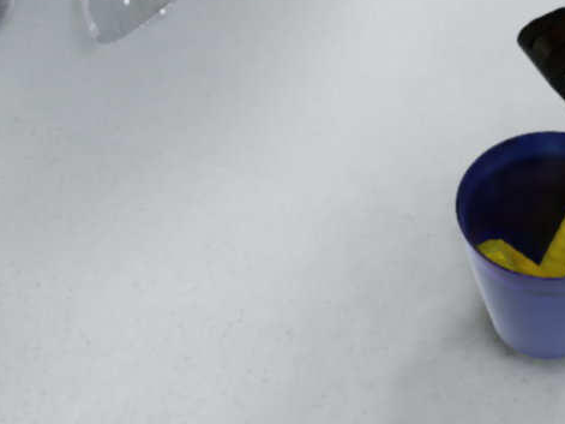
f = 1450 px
Question: what depth is point (175, 174) at
(A) 30.0 in
(B) 58.2 in
Answer: A

Question: Distance of point (364, 186) from the lens?
(A) 43.3 in
(B) 29.0 in
(C) 19.5 in
Answer: B

Question: What's the distance to point (58, 89) from the camera position?
(A) 65.0 in
(B) 32.0 in
Answer: B

Question: Need depth of point (222, 173) from the camera.
(A) 29.8 in
(B) 47.6 in
Answer: A

Question: What's the length of the vector from point (364, 71) to point (364, 186)?
(A) 5.7 in
(B) 3.2 in
(C) 1.8 in
Answer: B

Question: i need the depth for point (136, 309)
(A) 60.5 in
(B) 28.0 in
(C) 19.1 in
(D) 41.2 in
Answer: B

Question: Please report the distance between the lens and point (164, 90).
(A) 19.1 in
(B) 51.9 in
(C) 31.5 in
Answer: C

Question: Is point (364, 71) less than 60 in away from where the picture was taken?
(A) Yes
(B) No
Answer: A

